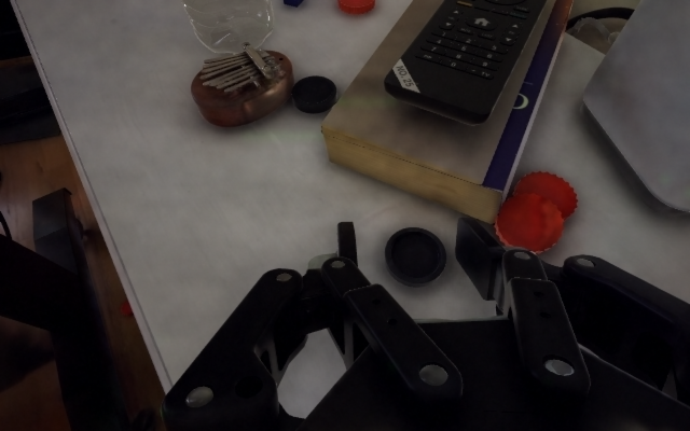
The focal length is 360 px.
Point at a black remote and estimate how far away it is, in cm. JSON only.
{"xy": [451, 75], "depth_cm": 18.3}
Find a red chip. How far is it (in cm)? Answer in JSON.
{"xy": [525, 228], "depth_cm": 18.6}
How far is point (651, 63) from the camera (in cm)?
17.8
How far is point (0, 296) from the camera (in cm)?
52.0
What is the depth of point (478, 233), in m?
0.148
